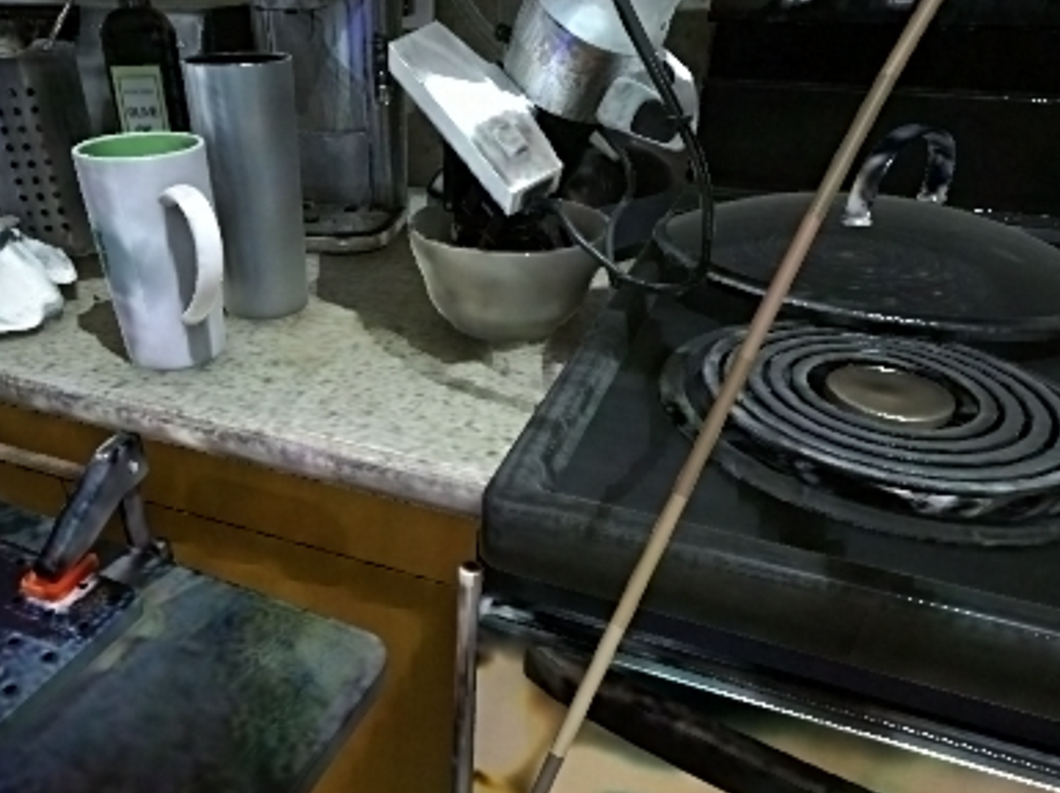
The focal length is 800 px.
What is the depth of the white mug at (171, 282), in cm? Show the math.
True span ~ 16.5 cm
Endpoints: (134, 132), (192, 365)
Apparent span = sqrt((192 - 134)**2 + (365 - 132)**2) = 240 px
Distance from the camera = focal length * true span / apparent span = 800 * 16.5 / 240 = 55.0 cm
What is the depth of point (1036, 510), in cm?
39.3
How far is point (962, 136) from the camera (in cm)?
67.2
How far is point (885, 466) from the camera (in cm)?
36.7
